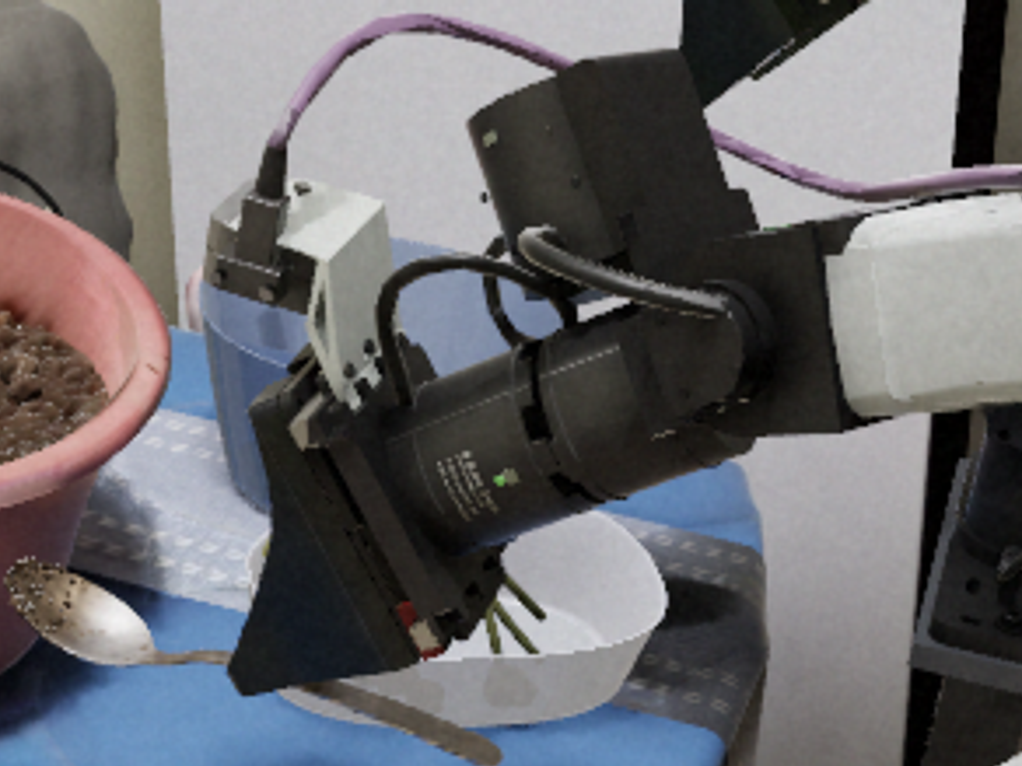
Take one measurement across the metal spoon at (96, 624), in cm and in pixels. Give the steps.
Physical span: about 6.7 cm
Edge pixels: (3, 578), (174, 664)
Apparent span = sqrt((174 - 3)^2 + (664 - 578)^2) = 191 px
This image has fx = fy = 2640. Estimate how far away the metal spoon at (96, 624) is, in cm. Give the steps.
Depth = focal length * physical span / apparent span = 2640 * 6.7 / 191 = 92.6 cm
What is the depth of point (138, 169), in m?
2.68
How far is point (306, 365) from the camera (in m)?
0.85
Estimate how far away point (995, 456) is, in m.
1.22
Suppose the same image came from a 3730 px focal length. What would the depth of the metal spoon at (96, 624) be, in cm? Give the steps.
Depth = focal length * physical span / apparent span = 3730 * 6.7 / 191 = 130.8 cm
